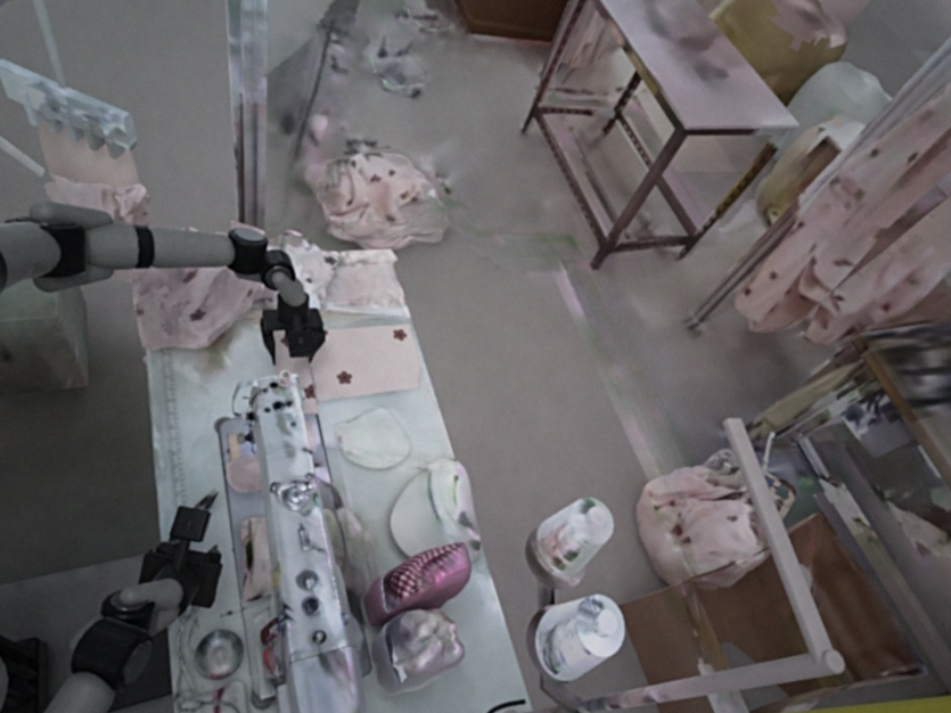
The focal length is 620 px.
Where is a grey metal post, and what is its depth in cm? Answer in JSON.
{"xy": [252, 115], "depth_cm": 124.6}
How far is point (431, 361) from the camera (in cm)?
228.4
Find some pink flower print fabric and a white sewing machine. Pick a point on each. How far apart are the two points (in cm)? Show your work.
Pink flower print fabric: pixel (376, 355), depth ≈ 129.7 cm
White sewing machine: pixel (292, 481), depth ≈ 89.2 cm
Gap across the image ≈ 20.0 cm
Depth gap = 129.7 - 89.2 = 40.5 cm
Straight-line distance = √(gap across the image² + depth gap²) = √(20.0² + 40.5²) = 45.2 cm
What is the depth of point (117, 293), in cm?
208.8
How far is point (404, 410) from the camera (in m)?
1.251
